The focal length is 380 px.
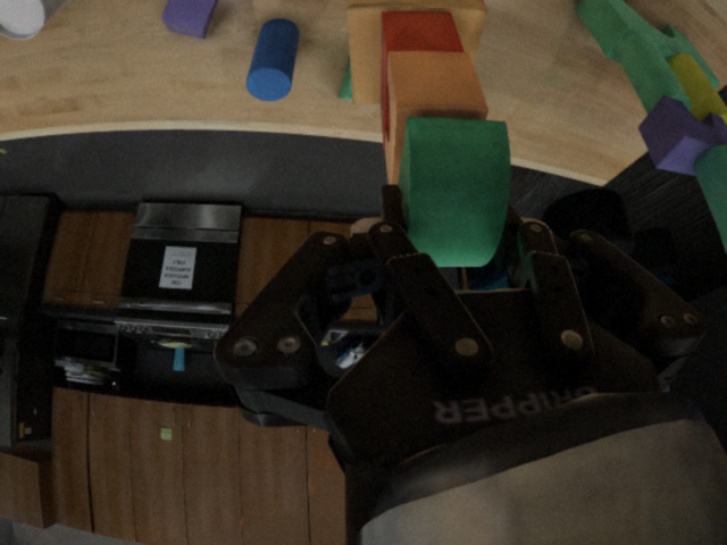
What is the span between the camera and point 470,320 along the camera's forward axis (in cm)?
8.0

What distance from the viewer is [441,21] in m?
0.155

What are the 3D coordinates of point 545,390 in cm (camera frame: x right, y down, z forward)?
(3.9, 2.5, 7.1)

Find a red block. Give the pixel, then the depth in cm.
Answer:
[395,27], 15.3 cm

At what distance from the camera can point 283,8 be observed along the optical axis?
10.78 inches

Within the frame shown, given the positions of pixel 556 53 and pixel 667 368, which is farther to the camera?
pixel 556 53

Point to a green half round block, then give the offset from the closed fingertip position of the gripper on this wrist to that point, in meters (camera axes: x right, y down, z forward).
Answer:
(439, 159), offset (-0.008, -0.007, -0.043)

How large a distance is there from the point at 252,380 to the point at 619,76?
0.480m

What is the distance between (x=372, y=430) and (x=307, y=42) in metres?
0.358

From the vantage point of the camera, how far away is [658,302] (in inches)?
3.40

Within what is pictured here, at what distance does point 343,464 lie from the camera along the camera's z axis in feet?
0.246

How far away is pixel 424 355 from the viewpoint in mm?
81

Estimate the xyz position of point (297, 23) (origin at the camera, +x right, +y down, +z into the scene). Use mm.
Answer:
(-61, -231, 291)

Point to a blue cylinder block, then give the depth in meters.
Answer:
(274, 45), 0.268 meters

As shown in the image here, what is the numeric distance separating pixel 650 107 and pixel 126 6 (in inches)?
17.45

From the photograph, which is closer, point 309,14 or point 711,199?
point 711,199

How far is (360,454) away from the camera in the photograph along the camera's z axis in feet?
0.207

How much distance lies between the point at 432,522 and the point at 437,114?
5.32 inches

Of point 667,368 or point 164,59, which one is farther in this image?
point 164,59

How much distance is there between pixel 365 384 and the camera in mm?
75
